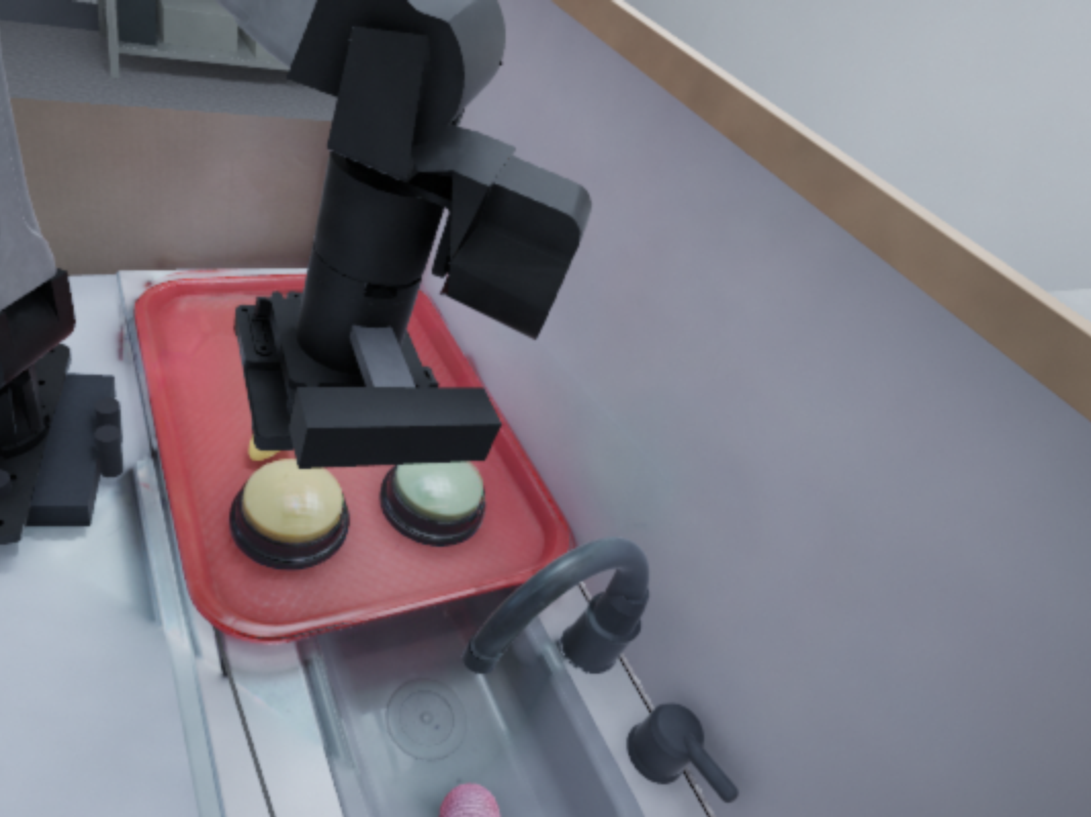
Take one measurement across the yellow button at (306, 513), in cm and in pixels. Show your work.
Actual size ≈ 8.9 cm
Edge pixels: (229, 513), (350, 513)
Size in the image = 350 - 229 = 121 px
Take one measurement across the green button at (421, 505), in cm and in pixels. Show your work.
Actual size ≈ 8.4 cm
Edge pixels: (381, 507), (484, 502)
Size in the image = √((484 - 381)² + (507 - 502)²) = 103 px
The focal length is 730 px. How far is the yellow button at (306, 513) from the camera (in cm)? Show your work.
Depth = focal length · actual size / size in the image = 730 · 8.9 / 121 = 53.7 cm
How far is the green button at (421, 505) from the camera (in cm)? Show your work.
Depth = focal length · actual size / size in the image = 730 · 8.4 / 103 = 59.5 cm
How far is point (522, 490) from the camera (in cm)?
65.1
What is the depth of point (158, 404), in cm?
59.7
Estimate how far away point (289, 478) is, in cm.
54.5
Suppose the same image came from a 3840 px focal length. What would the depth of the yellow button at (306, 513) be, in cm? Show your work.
Depth = focal length · actual size / size in the image = 3840 · 8.9 / 121 = 282.4 cm
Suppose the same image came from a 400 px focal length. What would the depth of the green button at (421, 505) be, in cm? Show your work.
Depth = focal length · actual size / size in the image = 400 · 8.4 / 103 = 32.6 cm
